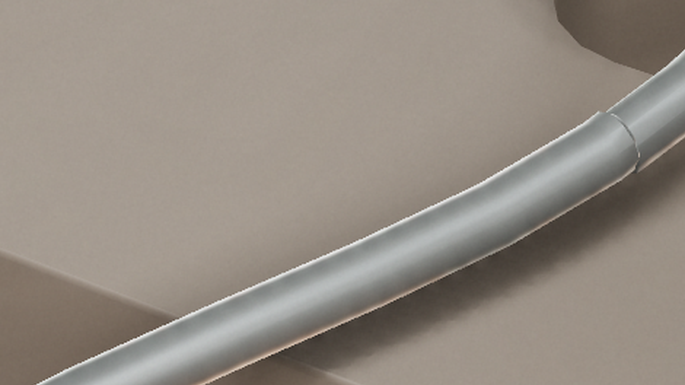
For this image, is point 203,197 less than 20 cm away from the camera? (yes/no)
No.
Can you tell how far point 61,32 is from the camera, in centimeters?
58.7
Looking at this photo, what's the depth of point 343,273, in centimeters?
53.4
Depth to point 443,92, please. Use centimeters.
58.0
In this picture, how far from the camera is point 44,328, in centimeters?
56.5
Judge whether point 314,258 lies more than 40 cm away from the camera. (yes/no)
Yes.
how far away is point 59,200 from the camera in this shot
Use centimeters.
56.7
